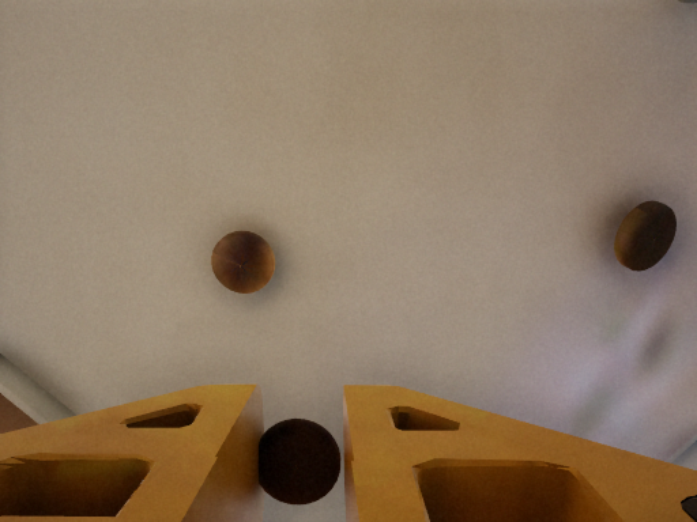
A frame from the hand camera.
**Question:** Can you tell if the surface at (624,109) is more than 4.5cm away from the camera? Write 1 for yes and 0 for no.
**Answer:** 1

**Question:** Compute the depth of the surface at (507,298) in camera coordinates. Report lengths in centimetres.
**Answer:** 11

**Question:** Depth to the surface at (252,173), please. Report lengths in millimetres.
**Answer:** 108

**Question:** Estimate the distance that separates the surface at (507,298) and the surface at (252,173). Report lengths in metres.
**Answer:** 0.04

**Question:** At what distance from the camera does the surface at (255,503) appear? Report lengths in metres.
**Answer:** 0.08

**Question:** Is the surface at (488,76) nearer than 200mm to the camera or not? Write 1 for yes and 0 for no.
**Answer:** 1

